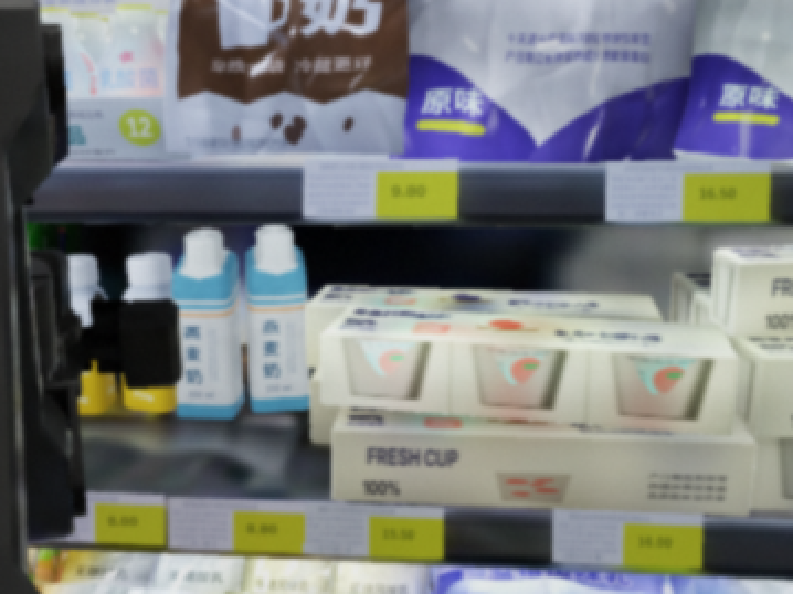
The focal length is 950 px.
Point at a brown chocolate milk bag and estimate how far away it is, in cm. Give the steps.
Pixel: (252, 18)
Endpoints: (170, 4), (406, 4)
Apparent size = 406 - 170 = 236 px
Physical size: about 14.2 cm
Distance = focal length * physical size / apparent size = 950 * 14.2 / 236 = 57.2 cm
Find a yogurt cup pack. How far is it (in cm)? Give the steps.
Pixel: (599, 455)
Endpoints: (331, 451), (755, 467)
Apparent size = sqrt((755 - 331)^2 + (467 - 451)^2) = 424 px
Physical size: about 26.9 cm
Distance = focal length * physical size / apparent size = 950 * 26.9 / 424 = 60.3 cm
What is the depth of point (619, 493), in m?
0.617
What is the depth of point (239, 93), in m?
0.577
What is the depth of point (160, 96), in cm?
62.1
